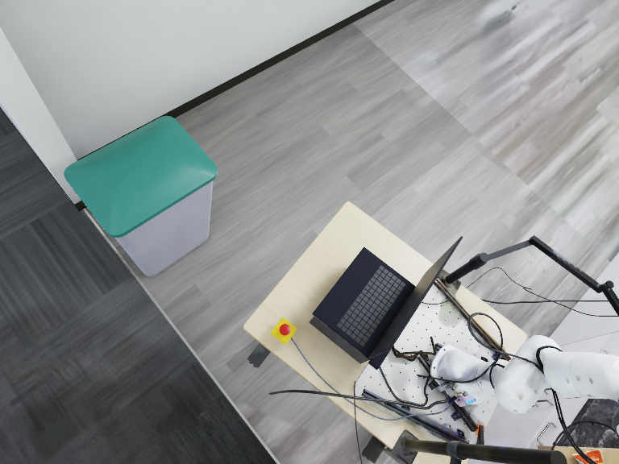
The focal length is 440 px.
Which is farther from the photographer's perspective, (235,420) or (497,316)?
(235,420)

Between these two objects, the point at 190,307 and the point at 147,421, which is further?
the point at 190,307

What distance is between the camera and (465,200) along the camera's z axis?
9.971ft

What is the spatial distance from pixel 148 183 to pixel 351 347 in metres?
1.054

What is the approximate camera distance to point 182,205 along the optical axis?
1977 mm

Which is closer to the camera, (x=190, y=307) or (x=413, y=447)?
(x=413, y=447)

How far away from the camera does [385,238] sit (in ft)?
5.936

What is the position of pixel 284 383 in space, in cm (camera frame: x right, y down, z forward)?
(-13.7, 81.4, 235.9)

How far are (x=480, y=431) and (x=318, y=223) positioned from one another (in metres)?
1.554

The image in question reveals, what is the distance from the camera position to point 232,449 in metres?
2.190

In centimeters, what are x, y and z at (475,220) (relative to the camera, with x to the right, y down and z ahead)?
(113.5, -8.0, 298.5)

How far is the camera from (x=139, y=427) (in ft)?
7.102

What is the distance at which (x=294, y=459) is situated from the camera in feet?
7.276

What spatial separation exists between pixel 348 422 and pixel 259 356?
0.596 metres

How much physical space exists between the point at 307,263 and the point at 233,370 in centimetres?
97.7

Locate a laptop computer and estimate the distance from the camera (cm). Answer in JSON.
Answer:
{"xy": [362, 292], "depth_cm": 152.6}

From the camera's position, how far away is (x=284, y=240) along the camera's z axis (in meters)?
2.697

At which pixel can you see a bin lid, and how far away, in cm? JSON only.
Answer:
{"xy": [155, 169], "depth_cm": 183.4}

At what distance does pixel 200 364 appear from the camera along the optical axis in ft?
7.636
